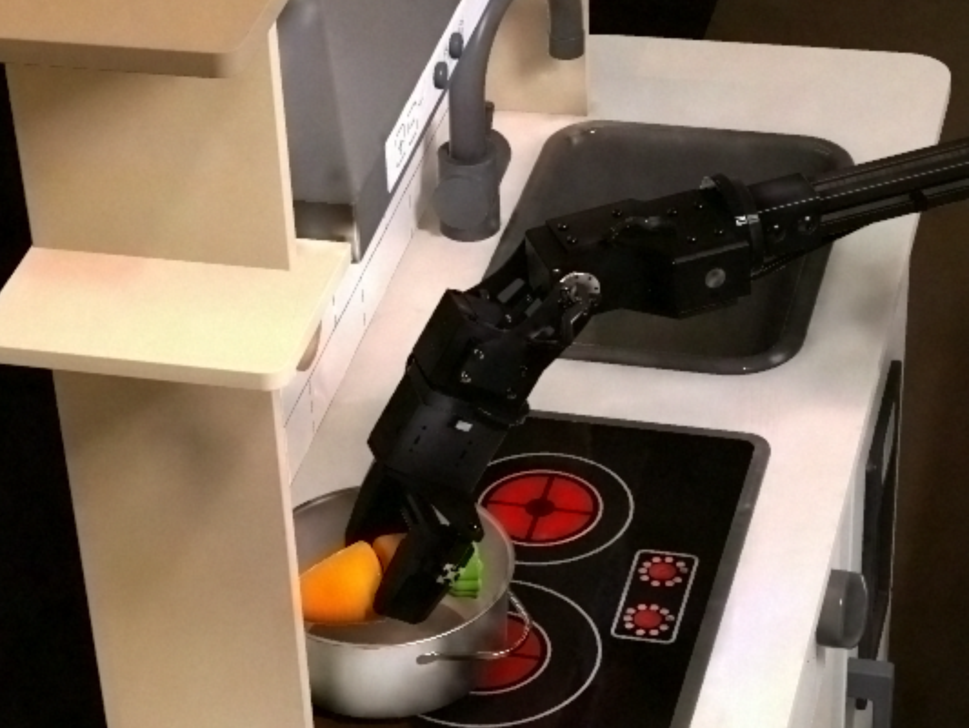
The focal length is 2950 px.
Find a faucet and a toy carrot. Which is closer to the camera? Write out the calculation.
Faucet: at (473, 192), depth ≈ 162.4 cm
Toy carrot: at (351, 568), depth ≈ 131.3 cm
Comparison: 131.3 < 162.4
Answer: toy carrot
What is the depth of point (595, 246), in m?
1.25
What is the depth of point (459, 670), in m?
1.31
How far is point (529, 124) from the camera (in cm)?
175.0
